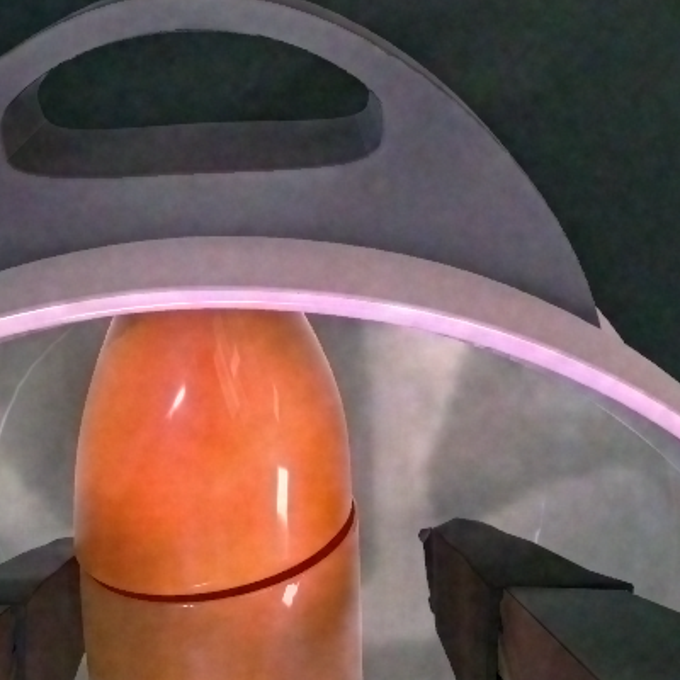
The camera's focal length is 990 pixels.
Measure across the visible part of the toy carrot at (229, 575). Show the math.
Physical size ~ 3.2 cm
Edge pixels: (80, 580), (360, 571)
Size in pixels = sqrt((360 - 80)**2 + (580 - 571)**2) = 280 px
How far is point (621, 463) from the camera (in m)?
0.128
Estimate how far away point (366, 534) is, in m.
0.140
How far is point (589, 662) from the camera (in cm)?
8.0
